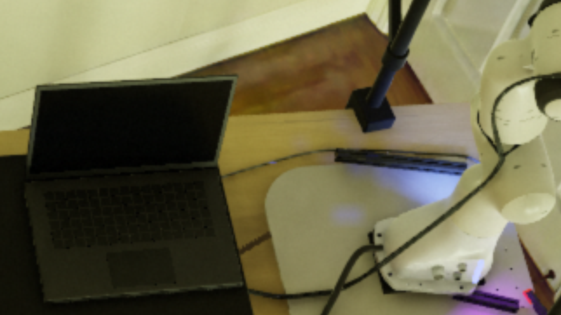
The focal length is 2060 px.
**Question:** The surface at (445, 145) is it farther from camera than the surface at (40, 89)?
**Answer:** Yes

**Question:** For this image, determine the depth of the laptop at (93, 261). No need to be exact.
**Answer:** About 11 ft

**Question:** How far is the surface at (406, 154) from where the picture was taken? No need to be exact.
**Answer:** About 13 ft

